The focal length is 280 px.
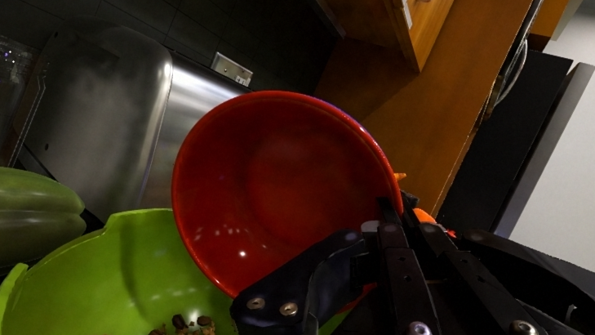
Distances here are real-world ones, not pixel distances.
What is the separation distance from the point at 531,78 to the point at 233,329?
1463 mm

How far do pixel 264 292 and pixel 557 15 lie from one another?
1.63 m

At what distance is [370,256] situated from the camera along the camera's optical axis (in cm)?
11.3

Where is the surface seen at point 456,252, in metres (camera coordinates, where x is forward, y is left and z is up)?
(0.093, -0.057, -0.030)

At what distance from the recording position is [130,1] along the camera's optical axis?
0.46 m

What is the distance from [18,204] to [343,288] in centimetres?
22.6

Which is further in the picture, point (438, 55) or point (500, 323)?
point (438, 55)

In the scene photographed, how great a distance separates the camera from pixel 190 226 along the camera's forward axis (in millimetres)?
197

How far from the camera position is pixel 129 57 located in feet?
0.94

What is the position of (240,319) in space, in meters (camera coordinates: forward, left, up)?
(0.081, 0.014, -0.041)

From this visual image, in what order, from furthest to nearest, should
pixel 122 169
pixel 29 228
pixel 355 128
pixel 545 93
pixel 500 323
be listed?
pixel 545 93 → pixel 122 169 → pixel 29 228 → pixel 355 128 → pixel 500 323

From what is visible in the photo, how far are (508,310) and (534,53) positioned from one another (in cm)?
151.9

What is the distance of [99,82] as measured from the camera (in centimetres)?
30.3

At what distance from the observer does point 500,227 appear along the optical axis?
110.0cm

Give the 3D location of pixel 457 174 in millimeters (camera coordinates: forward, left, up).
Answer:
(1207, -752, -31)

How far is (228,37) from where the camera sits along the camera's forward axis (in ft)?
1.99

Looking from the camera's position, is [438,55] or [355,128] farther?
[438,55]

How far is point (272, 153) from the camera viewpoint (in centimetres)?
20.3

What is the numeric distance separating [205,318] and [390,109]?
0.71 m

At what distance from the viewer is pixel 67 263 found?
0.18 m

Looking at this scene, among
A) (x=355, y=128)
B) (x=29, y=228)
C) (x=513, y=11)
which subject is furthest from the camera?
(x=513, y=11)

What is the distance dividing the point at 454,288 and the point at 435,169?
70.5 cm

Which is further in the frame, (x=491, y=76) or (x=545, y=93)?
(x=545, y=93)
